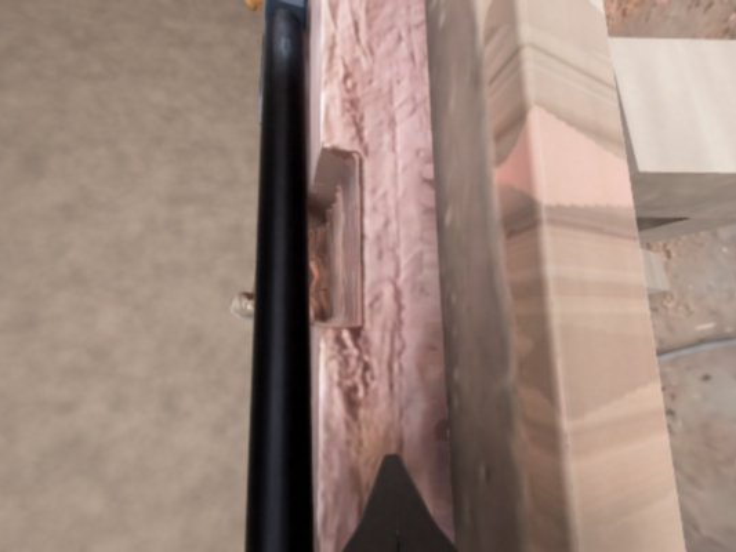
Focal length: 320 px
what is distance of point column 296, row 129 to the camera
15.8 centimetres.

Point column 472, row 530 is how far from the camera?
10.0 centimetres.

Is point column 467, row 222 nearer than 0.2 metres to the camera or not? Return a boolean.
True

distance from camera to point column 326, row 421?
10.5 centimetres.

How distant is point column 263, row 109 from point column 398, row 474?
16.7 centimetres.

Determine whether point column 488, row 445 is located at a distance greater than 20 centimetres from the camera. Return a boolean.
False

